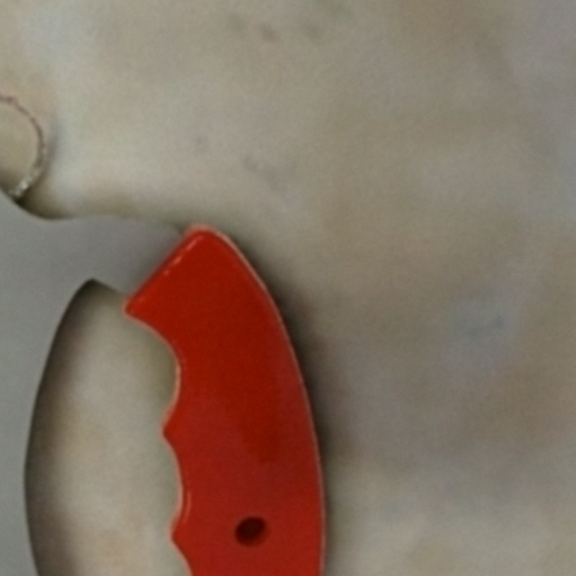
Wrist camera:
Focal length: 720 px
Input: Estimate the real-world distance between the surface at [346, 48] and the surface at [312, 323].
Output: 48 millimetres
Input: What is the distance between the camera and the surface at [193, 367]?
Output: 121 millimetres
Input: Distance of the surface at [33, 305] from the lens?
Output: 115 millimetres
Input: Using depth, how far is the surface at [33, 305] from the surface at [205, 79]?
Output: 47 millimetres
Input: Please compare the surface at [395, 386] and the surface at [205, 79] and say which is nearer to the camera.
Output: The surface at [205, 79]
